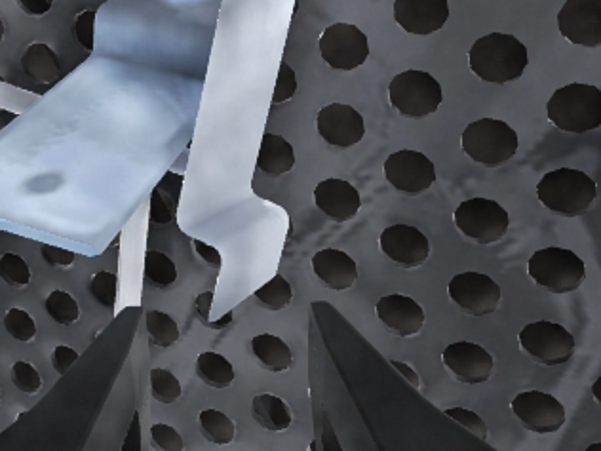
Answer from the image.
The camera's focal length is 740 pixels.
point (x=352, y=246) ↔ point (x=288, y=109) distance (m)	0.029
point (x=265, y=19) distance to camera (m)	0.114
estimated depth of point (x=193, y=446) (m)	0.176
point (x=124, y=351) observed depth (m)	0.091
